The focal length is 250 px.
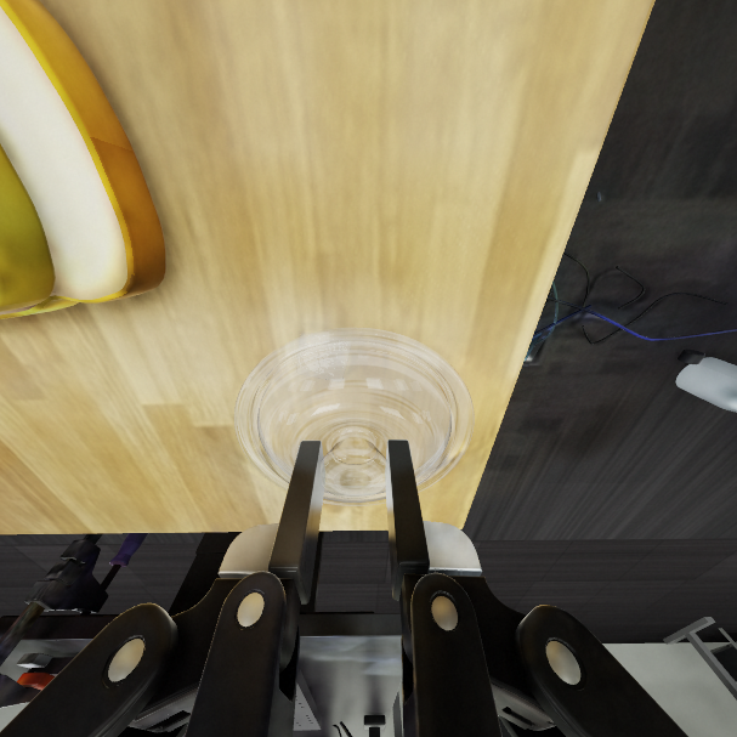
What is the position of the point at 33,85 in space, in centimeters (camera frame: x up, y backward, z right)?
(8.3, -6.6, -9.8)

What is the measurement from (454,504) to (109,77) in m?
0.300

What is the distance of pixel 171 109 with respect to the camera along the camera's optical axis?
0.276ft

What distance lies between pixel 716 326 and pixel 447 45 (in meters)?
1.511

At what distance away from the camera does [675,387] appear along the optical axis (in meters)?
1.080

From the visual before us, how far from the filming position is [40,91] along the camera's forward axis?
0.220 ft

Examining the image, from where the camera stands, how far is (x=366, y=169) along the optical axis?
0.096 m

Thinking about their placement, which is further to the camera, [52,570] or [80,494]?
[52,570]

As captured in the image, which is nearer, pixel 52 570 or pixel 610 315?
pixel 52 570

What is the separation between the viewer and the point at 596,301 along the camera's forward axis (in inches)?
34.39

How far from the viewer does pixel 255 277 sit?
0.114 m

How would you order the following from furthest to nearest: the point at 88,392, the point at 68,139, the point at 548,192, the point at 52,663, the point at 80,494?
the point at 52,663
the point at 80,494
the point at 88,392
the point at 548,192
the point at 68,139

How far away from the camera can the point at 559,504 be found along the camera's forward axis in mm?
1483

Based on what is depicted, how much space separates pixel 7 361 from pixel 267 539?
0.643 ft

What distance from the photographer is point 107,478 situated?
0.595 ft

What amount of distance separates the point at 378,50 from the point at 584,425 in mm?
1513

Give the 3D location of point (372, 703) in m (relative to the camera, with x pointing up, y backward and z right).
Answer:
(-0.620, -0.467, 0.004)

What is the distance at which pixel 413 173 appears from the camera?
9.7 cm

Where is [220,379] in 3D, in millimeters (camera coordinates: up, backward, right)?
(-6, -142, -88)

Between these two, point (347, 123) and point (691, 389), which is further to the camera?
point (691, 389)

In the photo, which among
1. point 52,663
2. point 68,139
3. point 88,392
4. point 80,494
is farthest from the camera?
point 52,663

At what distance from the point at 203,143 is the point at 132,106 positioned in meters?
0.024

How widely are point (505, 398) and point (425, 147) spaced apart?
0.451ft
